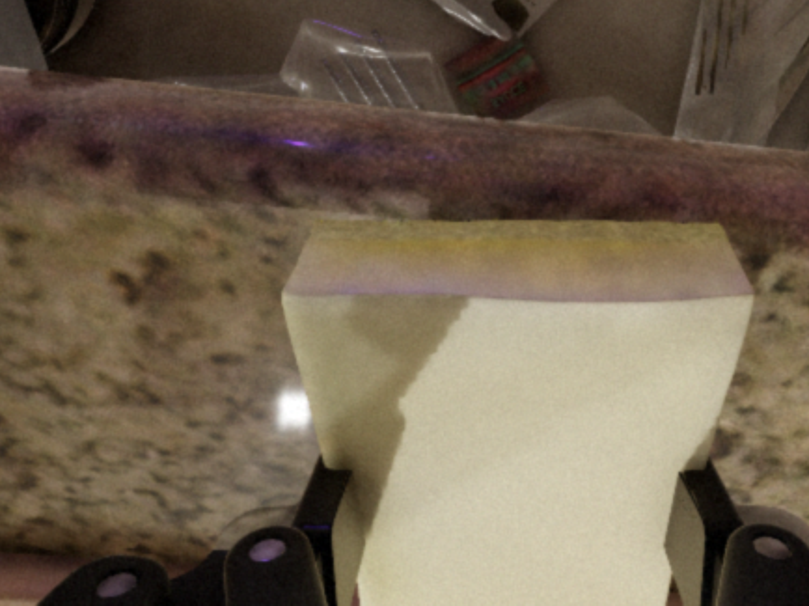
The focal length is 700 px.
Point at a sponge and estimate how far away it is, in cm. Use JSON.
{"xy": [599, 388], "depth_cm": 11.1}
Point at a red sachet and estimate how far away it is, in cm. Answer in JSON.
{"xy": [487, 69], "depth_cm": 26.5}
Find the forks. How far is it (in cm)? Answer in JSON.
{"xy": [733, 107], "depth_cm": 27.4}
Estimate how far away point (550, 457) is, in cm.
12.1
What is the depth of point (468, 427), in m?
0.116
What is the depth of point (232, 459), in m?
0.209
